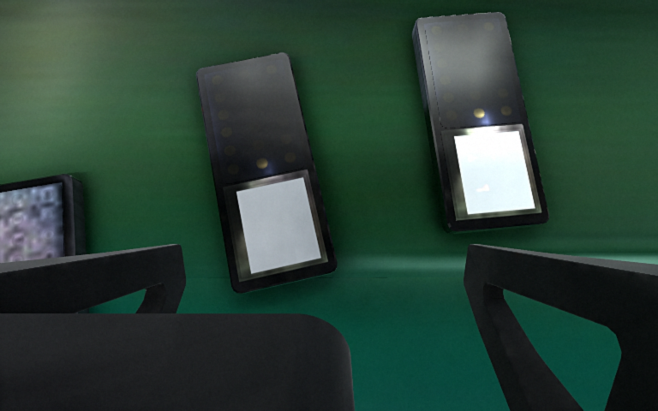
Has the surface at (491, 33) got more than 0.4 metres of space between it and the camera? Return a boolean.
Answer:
False
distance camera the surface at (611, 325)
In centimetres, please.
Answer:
Approx. 6.2 centimetres.
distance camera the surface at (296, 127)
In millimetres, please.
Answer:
Approx. 204 millimetres.
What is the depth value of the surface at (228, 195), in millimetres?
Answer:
Approx. 195 millimetres.
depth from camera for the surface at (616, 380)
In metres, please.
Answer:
Approx. 0.061 metres.
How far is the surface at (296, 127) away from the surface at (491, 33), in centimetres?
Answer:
Approx. 12.3 centimetres.
